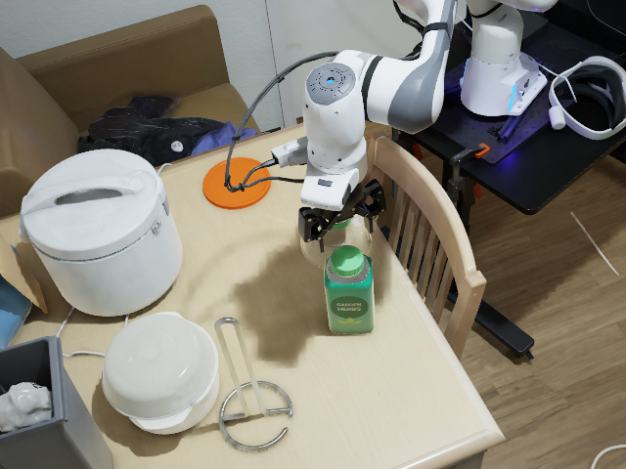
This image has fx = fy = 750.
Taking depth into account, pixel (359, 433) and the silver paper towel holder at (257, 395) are 0.19m apart.
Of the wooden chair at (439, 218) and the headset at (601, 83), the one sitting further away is the headset.
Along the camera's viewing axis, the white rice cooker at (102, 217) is 1.39m out.
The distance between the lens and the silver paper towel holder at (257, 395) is 1.30m.
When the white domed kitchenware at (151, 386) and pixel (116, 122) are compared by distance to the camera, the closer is the white domed kitchenware at (151, 386).
